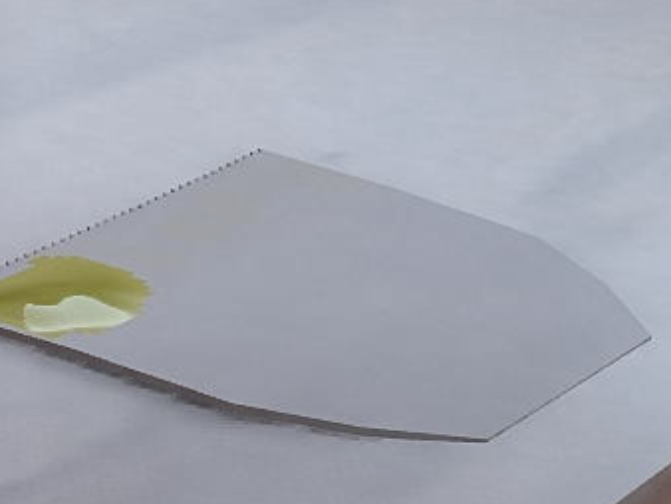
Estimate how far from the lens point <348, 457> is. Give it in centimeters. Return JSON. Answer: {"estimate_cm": 62.2}
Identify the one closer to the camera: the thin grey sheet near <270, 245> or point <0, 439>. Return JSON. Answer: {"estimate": "point <0, 439>"}
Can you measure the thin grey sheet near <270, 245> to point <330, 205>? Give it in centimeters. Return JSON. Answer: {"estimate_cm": 2.8}
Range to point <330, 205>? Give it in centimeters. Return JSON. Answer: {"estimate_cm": 72.9}
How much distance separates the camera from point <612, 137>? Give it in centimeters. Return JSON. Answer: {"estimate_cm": 80.0}
